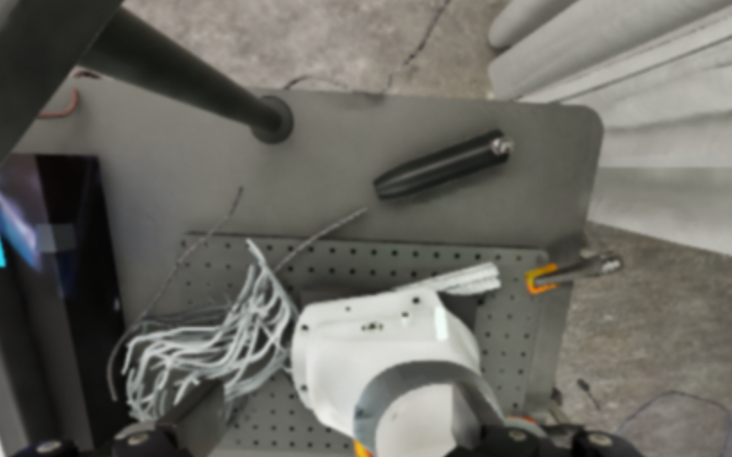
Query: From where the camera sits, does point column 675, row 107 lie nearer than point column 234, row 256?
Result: No.
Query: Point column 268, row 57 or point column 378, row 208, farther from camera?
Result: Point column 268, row 57.
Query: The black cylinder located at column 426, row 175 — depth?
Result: 44.0 centimetres.
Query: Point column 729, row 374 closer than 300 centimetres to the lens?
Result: Yes.
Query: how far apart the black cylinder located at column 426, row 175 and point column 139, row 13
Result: 125.9 centimetres.
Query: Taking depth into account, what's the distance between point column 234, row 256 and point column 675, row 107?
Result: 62.1 centimetres.
